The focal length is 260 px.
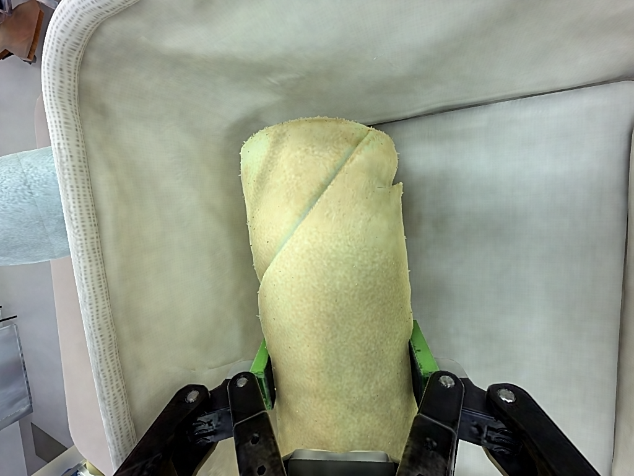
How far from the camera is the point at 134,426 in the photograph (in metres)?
0.102

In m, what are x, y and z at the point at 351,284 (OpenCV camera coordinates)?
(0.014, 0.018, 0.102)

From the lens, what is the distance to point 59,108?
82mm

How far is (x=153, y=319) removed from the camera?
11.3 cm

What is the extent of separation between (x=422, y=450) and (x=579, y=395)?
0.496ft

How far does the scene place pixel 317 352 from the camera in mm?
103

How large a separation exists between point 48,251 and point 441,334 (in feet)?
1.090

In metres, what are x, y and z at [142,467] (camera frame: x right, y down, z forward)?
(-0.054, 0.071, 0.079)

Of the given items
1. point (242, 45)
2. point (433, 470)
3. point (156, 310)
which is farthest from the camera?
point (156, 310)

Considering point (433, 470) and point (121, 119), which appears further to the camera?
point (121, 119)

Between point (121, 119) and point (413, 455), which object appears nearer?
point (413, 455)

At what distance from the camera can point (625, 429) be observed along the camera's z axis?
0.141 meters

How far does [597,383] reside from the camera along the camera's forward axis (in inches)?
5.79

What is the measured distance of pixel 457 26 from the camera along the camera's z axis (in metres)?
0.089

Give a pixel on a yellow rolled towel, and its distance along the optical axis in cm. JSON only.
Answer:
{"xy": [298, 219], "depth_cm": 10.6}

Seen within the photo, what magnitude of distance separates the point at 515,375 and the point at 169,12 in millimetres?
245

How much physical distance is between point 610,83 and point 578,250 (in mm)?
84

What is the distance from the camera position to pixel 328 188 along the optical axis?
0.101m
